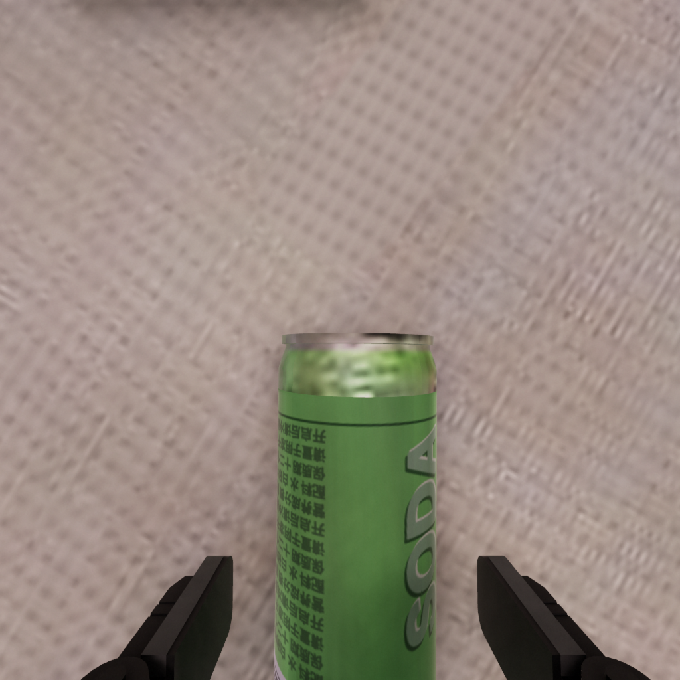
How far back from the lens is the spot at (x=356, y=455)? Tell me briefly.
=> It's about 97 mm away.
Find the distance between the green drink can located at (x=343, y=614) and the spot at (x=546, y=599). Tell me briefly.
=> 53 mm
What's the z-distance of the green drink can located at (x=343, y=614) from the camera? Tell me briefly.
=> 96 mm from the camera.
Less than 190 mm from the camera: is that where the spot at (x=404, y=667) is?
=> yes
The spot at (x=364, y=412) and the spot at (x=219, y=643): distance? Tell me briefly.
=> Close to 73 mm.
